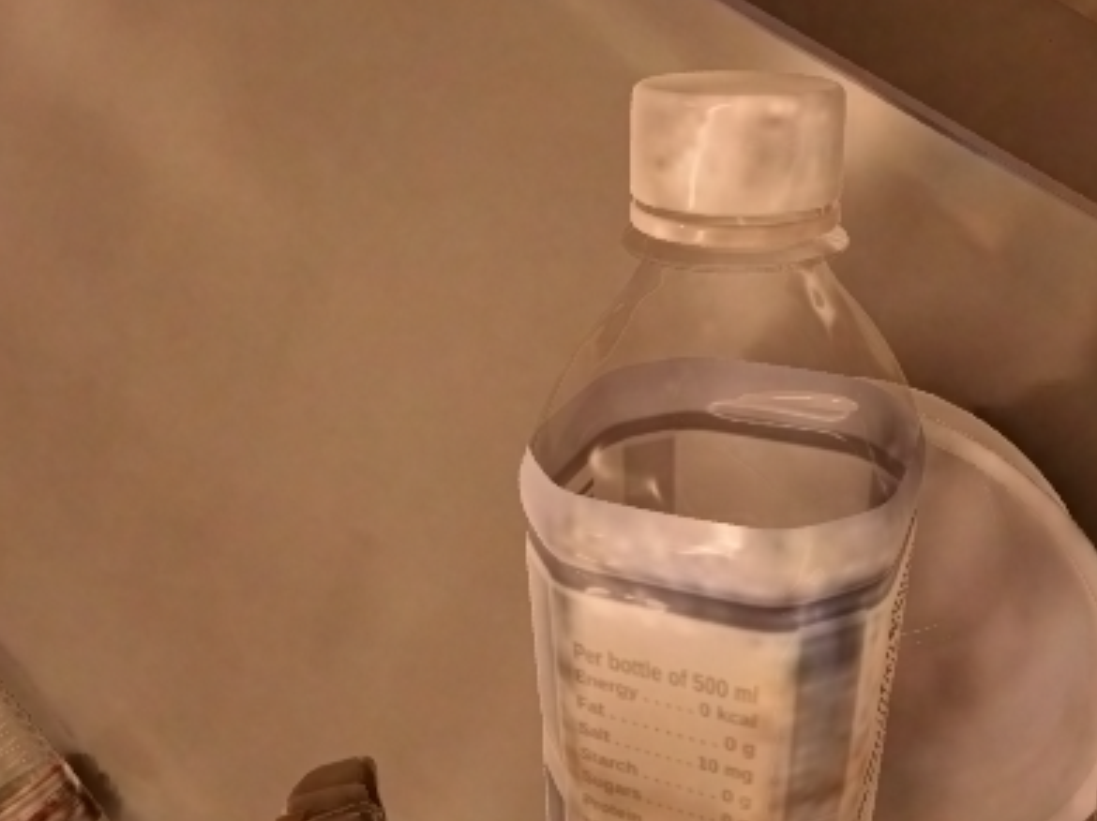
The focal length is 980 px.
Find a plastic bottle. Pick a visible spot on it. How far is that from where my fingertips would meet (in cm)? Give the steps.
Where the fingertips would meet: pixel (732, 797), depth: about 16.6 cm
Plastic bottle: pixel (772, 614), depth: about 13.9 cm
Forward = object depth - fingertip depth = 13.9 - 16.6 = -2.7 cm
Right of the fingertips: about 0.4 cm
Down from the fingertips: about -3.5 cm
Total distance = sqrt(forward^2 + right^2 + down^2) = sqrt((-2.7)^2 + 0.4^2 + (-3.5)^2) = 4.4 cm
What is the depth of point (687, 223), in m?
0.132
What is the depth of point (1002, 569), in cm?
25.1
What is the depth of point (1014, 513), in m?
0.239
